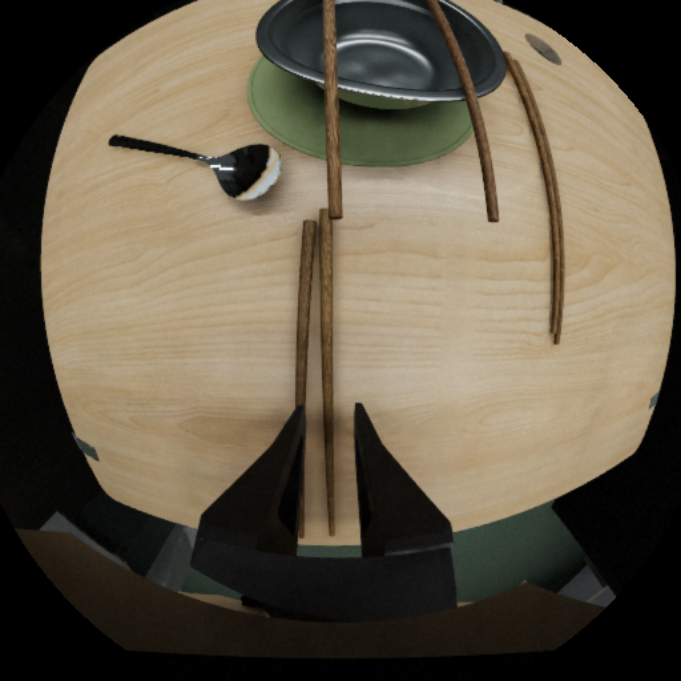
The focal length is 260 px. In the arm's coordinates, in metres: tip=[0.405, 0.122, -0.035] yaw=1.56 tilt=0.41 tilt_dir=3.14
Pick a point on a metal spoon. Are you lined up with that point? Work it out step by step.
Metal spoon: at (252, 166)
Where the gripper would land: (331, 391)
Gap right in the image ~ -0.046 m
Gap up in the image ~ 0.135 m
Image right, in the arm's axes = (cos(yaw), sin(yaw)) = (cos(1.56), sin(1.56)) = (0.011, 1.000)
Image up, in the arm's axes = (-sin(yaw), cos(yaw)) = (-1.000, 0.011)
Move = gap right * image right + gap up * image up = -0.046 * (0.011, 1.000) + 0.135 * (-1.000, 0.011) = (-0.136, -0.045) m
Target = tip + move = (0.405, 0.122) + (-0.136, -0.045) = (0.269, 0.077) m
Distance to move = sqrt((-0.136)**2 + (-0.045)**2) = 0.143 m
Lined up (within 0.02 m)? 0.143 >= 0.02, so no
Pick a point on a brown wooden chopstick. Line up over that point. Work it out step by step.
Brown wooden chopstick: at (329, 81)
Where the gripper would land: (331, 391)
Gap right in the image ~ 0.001 m
Gap up in the image ~ 0.148 m
Image right, in the arm's axes = (cos(yaw), sin(yaw)) = (cos(1.56), sin(1.56)) = (0.011, 1.000)
Image up, in the arm's axes = (-sin(yaw), cos(yaw)) = (-1.000, 0.011)
Move = gap right * image right + gap up * image up = 0.001 * (0.011, 1.000) + 0.148 * (-1.000, 0.011) = (-0.148, 0.003) m
Target = tip + move = (0.405, 0.122) + (-0.148, 0.003) = (0.257, 0.125) m
Distance to move = sqrt((-0.148)**2 + 0.003**2) = 0.148 m
Lined up before the move (within 0.02 m)? 0.148 >= 0.02, so no
